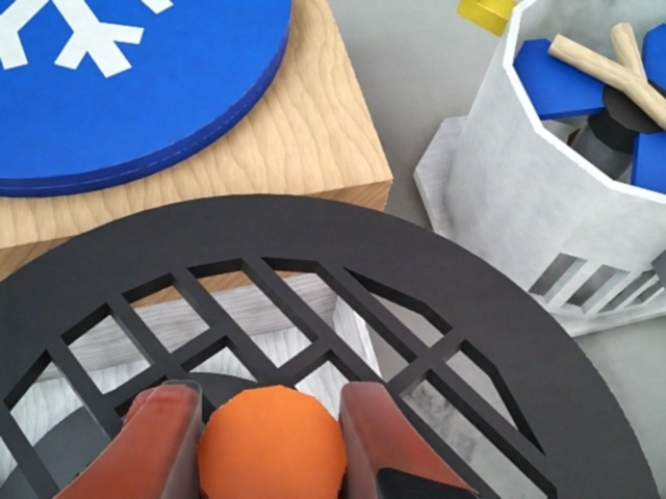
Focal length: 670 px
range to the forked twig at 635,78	26cm.
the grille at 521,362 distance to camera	14cm.
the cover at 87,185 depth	18cm.
